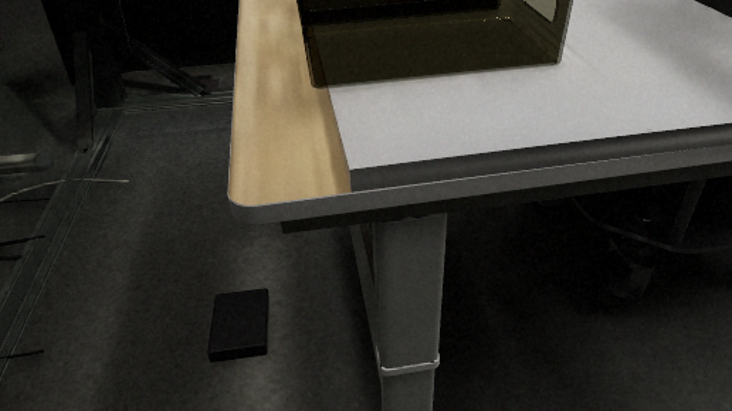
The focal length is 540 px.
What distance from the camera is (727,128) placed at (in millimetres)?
445

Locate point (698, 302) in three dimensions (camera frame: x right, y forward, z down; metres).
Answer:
(0.698, 1.122, 0.204)

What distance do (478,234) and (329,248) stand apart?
0.36 metres

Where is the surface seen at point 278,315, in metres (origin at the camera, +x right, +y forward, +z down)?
(-0.181, 1.134, 0.228)

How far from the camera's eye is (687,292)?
3.751ft

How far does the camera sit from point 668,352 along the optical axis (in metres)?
1.03

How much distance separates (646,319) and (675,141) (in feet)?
2.54

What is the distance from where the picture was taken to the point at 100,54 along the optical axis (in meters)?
1.69

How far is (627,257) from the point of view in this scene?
100.6cm

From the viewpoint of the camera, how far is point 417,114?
47.7cm

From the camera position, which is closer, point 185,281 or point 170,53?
point 185,281

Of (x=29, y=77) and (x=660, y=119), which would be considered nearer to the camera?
(x=660, y=119)

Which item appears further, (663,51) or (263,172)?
(663,51)

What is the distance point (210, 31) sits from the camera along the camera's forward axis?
6.545ft

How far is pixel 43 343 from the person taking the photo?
109.9 cm

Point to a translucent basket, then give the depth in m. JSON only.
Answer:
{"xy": [485, 26], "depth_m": 0.507}

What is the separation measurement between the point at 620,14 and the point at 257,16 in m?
0.48

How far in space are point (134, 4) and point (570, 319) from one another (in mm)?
1756
